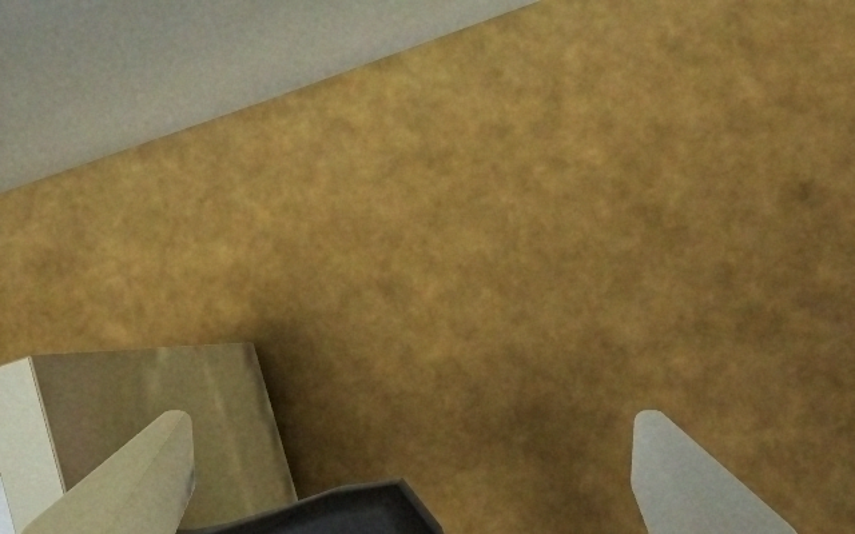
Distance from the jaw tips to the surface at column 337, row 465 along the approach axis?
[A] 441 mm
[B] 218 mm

[B] 218 mm

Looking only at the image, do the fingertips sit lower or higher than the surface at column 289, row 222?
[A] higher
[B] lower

[B] lower

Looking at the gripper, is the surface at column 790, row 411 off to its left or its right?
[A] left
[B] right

[B] right

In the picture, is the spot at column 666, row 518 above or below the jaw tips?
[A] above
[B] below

[B] below

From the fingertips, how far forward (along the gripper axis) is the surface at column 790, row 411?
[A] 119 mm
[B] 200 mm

[B] 200 mm

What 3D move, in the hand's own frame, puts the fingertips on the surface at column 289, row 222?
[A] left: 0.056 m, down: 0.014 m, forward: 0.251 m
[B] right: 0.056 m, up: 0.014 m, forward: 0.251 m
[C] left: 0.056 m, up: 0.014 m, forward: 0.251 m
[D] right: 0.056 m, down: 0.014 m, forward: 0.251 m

[A] left: 0.056 m, down: 0.014 m, forward: 0.251 m

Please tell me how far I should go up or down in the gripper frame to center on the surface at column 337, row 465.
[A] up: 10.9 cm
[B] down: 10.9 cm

[B] down: 10.9 cm

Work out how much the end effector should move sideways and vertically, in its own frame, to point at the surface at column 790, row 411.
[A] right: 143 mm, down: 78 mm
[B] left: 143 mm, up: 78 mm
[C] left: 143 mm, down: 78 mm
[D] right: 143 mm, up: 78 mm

[A] right: 143 mm, down: 78 mm

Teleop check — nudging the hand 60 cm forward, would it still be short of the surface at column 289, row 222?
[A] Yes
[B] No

[B] No

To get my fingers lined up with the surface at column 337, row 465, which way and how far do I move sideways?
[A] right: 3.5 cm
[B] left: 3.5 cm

[B] left: 3.5 cm

